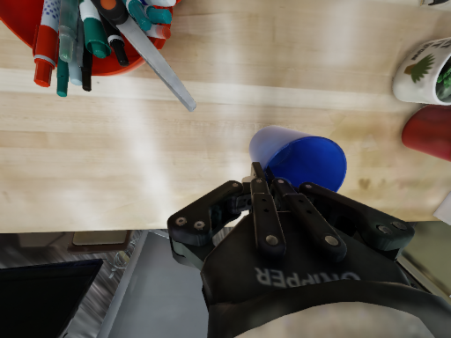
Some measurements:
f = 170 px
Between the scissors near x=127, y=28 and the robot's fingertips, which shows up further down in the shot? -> The robot's fingertips
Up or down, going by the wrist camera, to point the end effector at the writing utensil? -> Up
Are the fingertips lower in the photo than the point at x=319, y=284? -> No
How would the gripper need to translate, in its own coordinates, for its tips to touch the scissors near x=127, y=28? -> Left by 0.112 m, up by 0.118 m, forward by 0.016 m
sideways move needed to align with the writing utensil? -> Left by 0.159 m
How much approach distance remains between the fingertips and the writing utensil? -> 0.009 m
